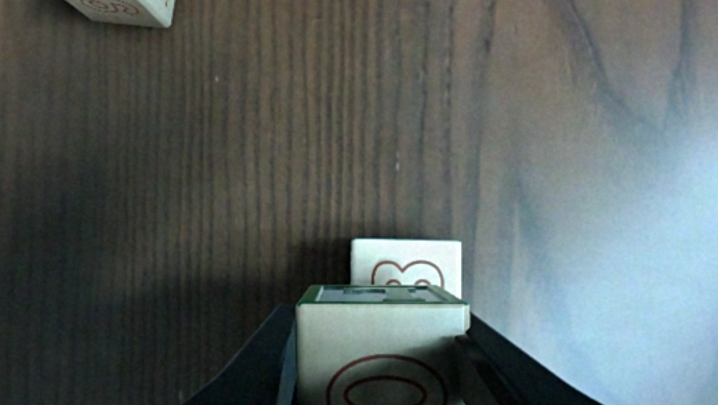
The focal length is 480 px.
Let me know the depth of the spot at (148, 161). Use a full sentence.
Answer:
From where the picture was taken, the spot at (148, 161) is about 162 mm away.
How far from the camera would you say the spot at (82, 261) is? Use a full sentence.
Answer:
The spot at (82, 261) has a depth from the camera of 159 mm.
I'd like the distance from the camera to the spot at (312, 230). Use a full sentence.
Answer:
Along the camera's viewing axis, the spot at (312, 230) is 158 mm out.
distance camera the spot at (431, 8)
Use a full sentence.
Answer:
The depth of the spot at (431, 8) is 164 mm.
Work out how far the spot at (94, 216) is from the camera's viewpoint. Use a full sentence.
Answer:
From the lens, the spot at (94, 216) is about 160 mm away.
